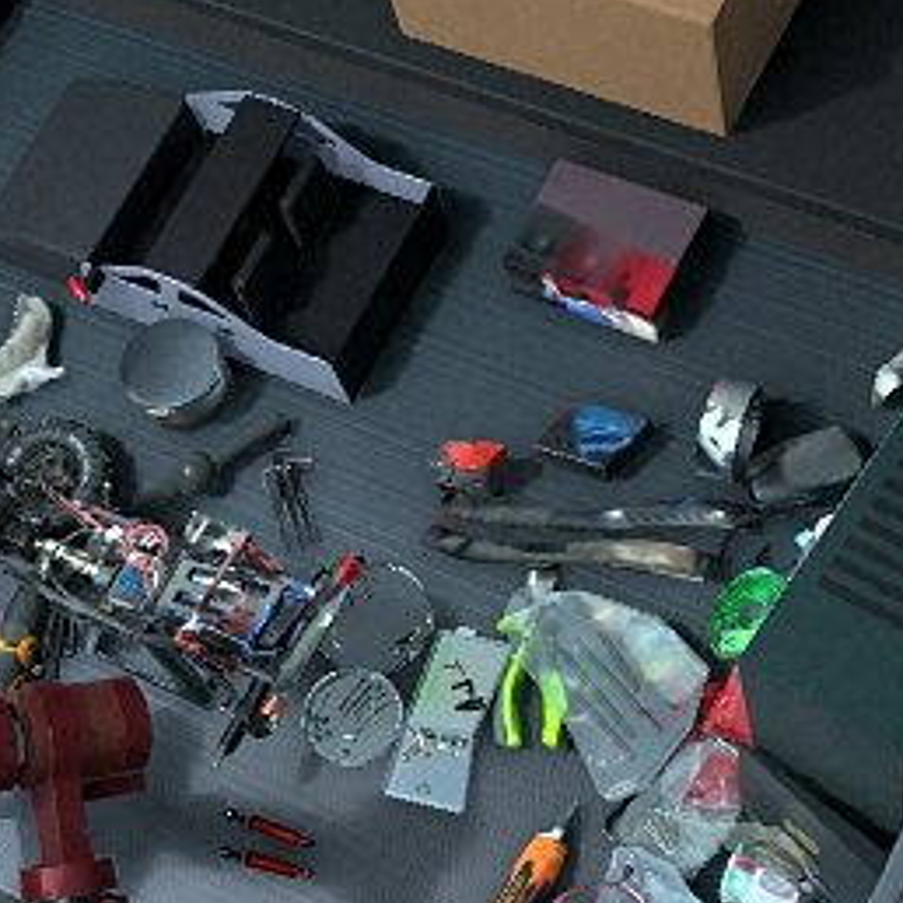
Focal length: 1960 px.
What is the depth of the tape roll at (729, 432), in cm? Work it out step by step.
Real span ~ 7.0 cm
Edge pixels: (717, 479), (741, 382)
Span in the image = sqrt((741 - 717)**2 + (479 - 382)**2) = 100 px
Depth = focal length * real span / span in the image = 1960 * 7.0 / 100 = 137.2 cm
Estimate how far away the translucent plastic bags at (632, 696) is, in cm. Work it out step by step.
Real span ~ 14.3 cm
Edge pixels: (566, 591), (669, 755)
Span in the image = sqrt((669 - 566)**2 + (755 - 591)**2) = 194 px
Depth = focal length * real span / span in the image = 1960 * 14.3 / 194 = 144.5 cm
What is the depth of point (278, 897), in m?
1.404
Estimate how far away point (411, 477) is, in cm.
149.7
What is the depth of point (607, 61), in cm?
112.0
